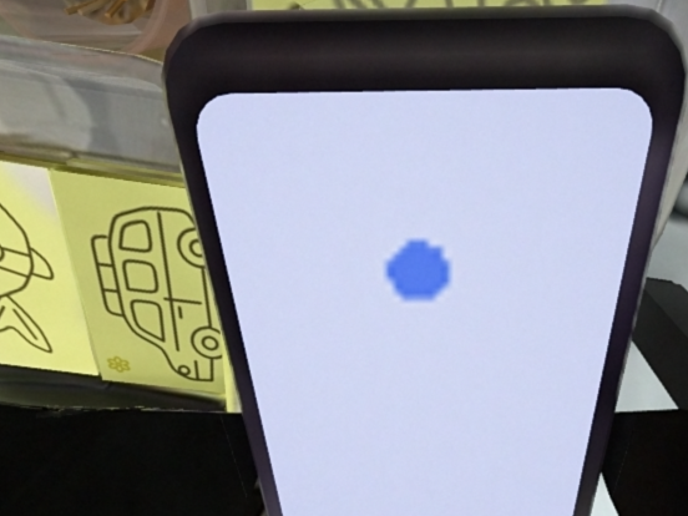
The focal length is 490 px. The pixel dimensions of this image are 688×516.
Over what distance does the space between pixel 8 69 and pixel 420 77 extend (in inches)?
9.75

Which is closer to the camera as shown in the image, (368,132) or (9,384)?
(368,132)

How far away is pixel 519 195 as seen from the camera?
0.248ft

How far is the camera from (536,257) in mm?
78

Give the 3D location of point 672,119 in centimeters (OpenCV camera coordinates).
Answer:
(4.8, -2.0, 6.8)

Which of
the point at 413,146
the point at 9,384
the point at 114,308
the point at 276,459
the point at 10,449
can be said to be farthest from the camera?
the point at 9,384

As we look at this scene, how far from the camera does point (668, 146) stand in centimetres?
6.9

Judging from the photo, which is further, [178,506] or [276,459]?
[276,459]

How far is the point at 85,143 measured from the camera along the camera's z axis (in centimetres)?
27.4

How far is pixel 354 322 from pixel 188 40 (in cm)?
4.7

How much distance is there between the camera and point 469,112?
2.89 inches

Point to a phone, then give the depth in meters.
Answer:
(395, 178), 0.079 meters

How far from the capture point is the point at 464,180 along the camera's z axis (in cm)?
7.7

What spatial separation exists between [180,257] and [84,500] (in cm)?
21.1

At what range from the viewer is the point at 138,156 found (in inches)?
10.68

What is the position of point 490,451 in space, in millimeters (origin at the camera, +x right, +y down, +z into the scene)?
(31, 41, 94)

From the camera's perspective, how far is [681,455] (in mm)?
64

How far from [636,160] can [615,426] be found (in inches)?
2.13
